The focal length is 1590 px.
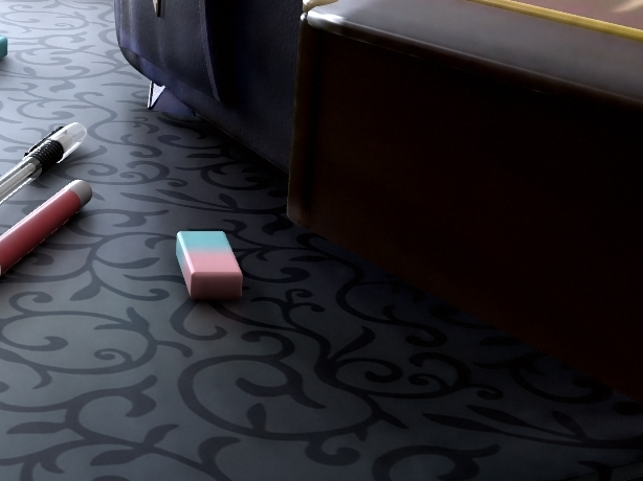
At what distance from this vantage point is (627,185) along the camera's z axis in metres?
0.35

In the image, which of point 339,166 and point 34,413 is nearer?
point 339,166

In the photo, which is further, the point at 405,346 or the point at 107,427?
the point at 405,346

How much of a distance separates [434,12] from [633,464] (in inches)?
6.50

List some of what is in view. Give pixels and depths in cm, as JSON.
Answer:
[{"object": "pink blue eraser", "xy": [196, 256], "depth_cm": 61.0}, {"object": "pink pen", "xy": [16, 245], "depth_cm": 61.1}]

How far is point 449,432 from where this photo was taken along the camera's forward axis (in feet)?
1.67

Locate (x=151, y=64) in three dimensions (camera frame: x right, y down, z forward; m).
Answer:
(-0.090, -0.093, 0.839)

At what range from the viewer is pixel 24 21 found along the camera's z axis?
3.348ft

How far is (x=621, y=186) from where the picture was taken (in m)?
0.35

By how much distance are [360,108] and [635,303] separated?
4.74 inches

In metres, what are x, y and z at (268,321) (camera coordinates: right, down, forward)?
(-0.019, 0.030, 0.585)

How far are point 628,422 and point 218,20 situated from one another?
31.5 centimetres

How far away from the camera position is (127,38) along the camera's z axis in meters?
0.85

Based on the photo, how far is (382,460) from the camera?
488mm

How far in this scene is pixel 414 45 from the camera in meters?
0.41

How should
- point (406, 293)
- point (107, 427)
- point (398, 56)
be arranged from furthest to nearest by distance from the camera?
point (406, 293)
point (107, 427)
point (398, 56)

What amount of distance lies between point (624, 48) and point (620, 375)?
0.247ft

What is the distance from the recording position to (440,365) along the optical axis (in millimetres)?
559
